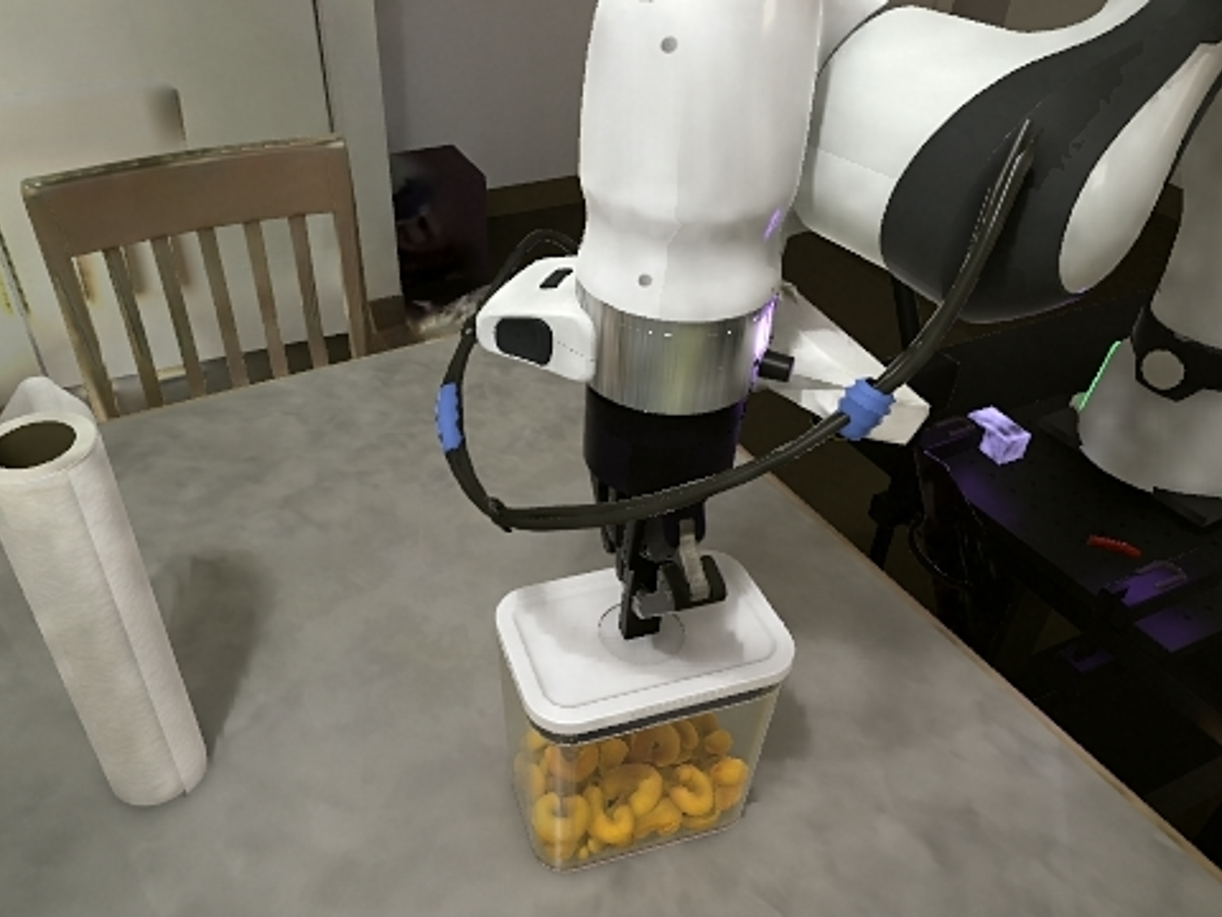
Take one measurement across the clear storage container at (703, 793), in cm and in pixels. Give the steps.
Physical size ~ 15.3 cm
Edges: (506, 751), (748, 788)
Size in pixels = sqrt((748 - 506)**2 + (788 - 751)**2) = 245 px
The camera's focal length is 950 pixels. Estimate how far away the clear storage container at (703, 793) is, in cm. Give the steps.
Distance = focal length * physical size / size in pixels = 950 * 15.3 / 245 = 59.3 cm
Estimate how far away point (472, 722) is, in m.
0.698
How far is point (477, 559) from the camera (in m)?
0.836
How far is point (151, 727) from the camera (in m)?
0.606
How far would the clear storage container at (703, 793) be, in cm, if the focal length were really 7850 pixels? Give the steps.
Distance = focal length * physical size / size in pixels = 7850 * 15.3 / 245 = 490.2 cm
